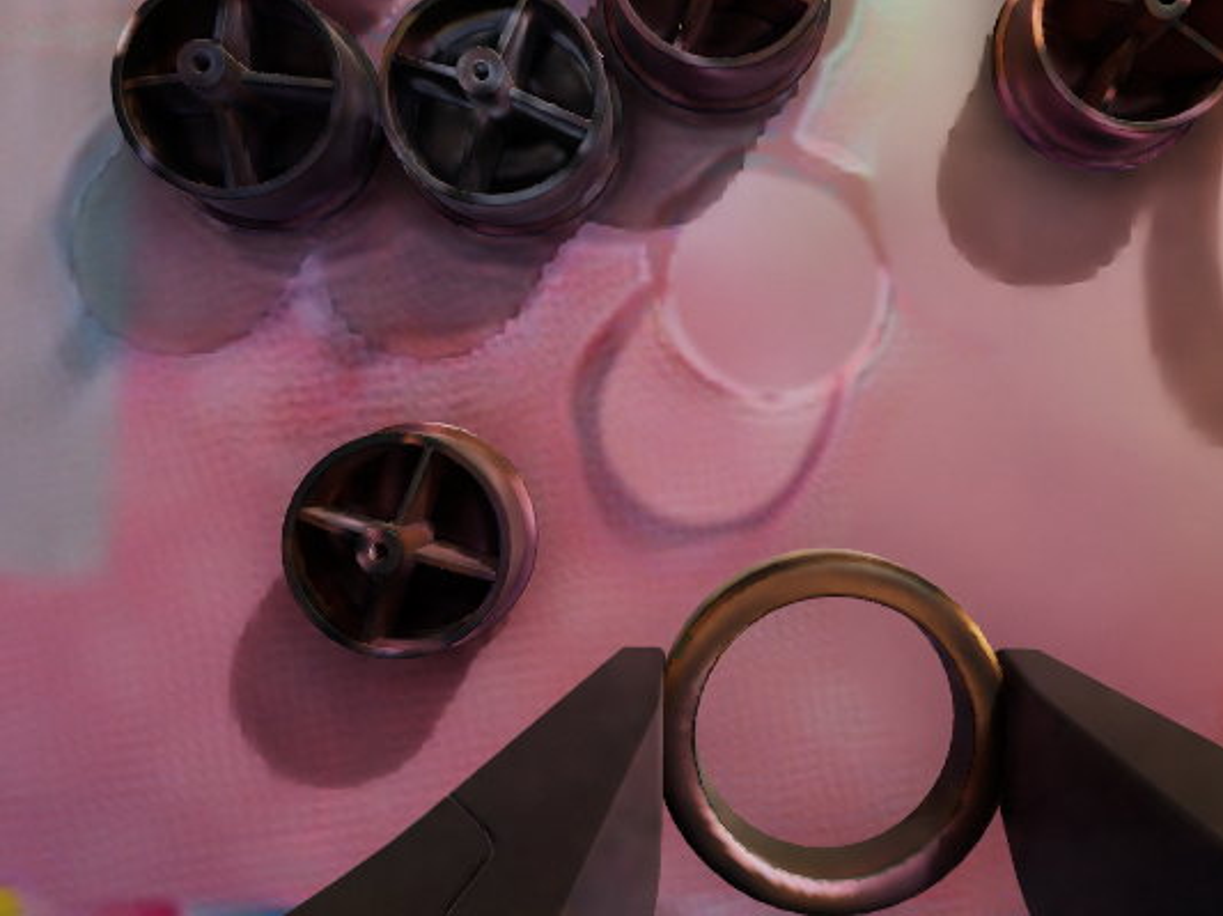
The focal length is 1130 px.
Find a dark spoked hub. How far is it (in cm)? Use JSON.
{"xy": [531, 113], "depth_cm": 13.0}
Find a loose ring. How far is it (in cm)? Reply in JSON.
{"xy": [868, 866], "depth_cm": 10.3}
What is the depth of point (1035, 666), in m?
0.100
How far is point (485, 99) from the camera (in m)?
0.122
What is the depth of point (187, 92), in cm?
12.8
